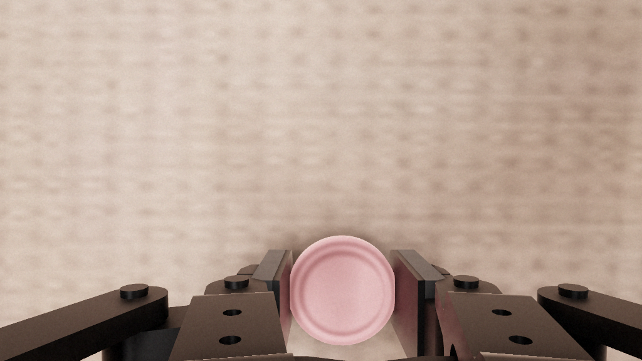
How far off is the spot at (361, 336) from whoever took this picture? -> 12 centimetres
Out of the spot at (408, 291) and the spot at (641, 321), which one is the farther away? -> The spot at (408, 291)
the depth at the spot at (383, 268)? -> 12 centimetres
